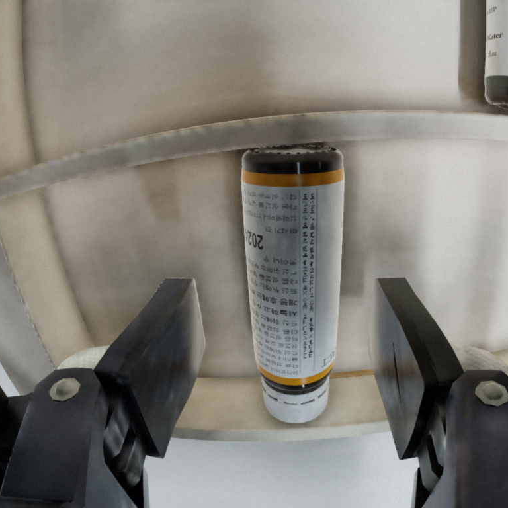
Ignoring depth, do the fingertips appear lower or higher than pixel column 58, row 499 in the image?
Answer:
Higher
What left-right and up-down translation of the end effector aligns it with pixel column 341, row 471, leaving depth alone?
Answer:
Right by 0.025 metres and down by 0.114 metres
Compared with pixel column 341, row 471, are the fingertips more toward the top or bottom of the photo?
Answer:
Top
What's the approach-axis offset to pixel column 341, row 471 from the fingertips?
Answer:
0.020 metres
